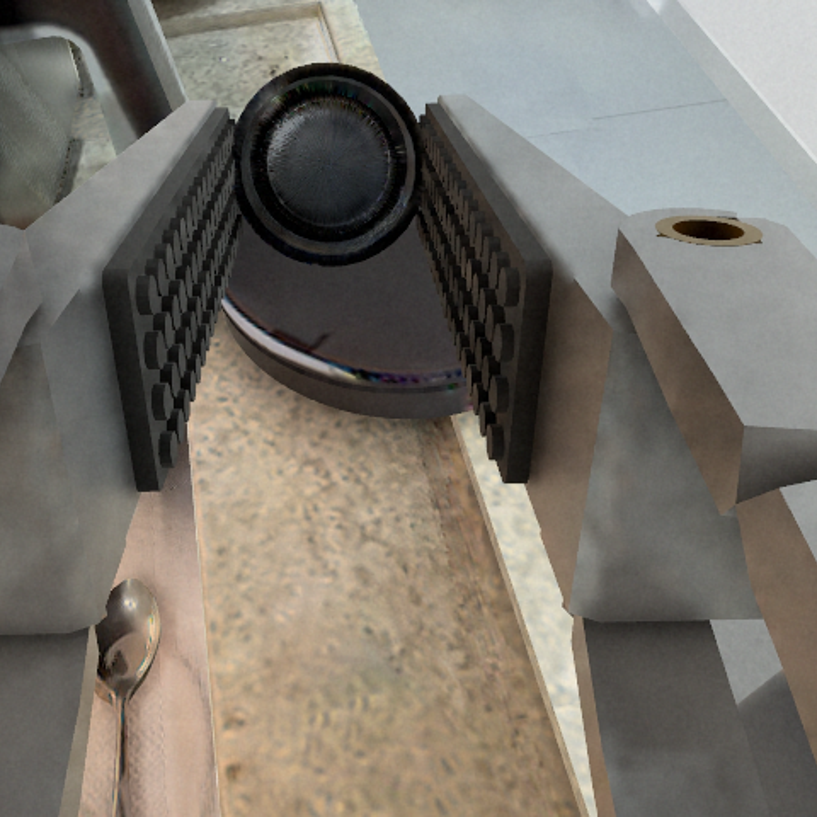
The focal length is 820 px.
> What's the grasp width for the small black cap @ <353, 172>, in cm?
I'd say 2.8 cm.
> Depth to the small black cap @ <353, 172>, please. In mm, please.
Roughly 133 mm from the viewpoint.
